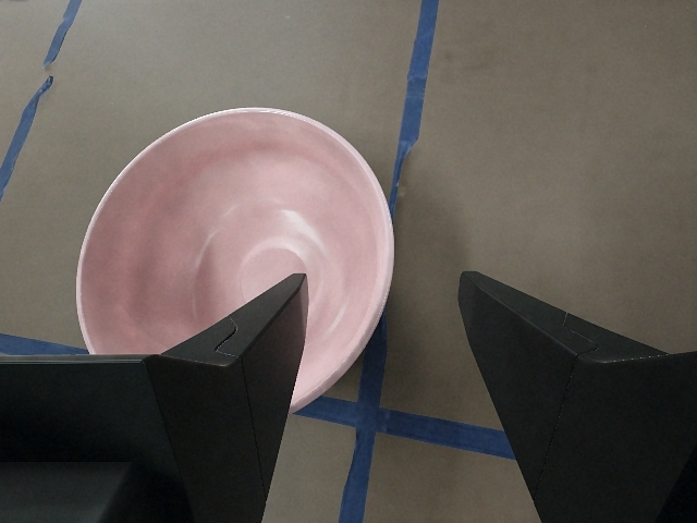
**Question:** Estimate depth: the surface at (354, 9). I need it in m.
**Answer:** Around 0.228 m

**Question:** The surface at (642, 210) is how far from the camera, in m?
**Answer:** Around 0.173 m

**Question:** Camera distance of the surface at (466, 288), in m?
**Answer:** Around 0.105 m

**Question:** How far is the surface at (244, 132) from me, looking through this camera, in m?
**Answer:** Around 0.158 m

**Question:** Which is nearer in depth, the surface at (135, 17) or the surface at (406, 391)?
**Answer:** The surface at (406, 391)

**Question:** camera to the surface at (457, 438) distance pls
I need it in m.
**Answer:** Around 0.161 m

